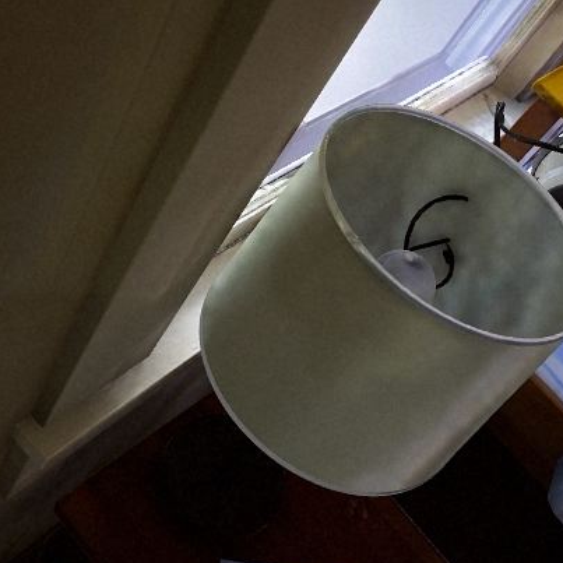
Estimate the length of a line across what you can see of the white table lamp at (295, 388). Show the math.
Actual size ≈ 52.9 cm
Opposite edges: (172, 516), (517, 162)
Apparent size = √((517 - 172)² + (516 - 162)²) = 494 px
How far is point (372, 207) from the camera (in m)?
0.904
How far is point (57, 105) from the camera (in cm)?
42.8
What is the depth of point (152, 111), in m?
0.510
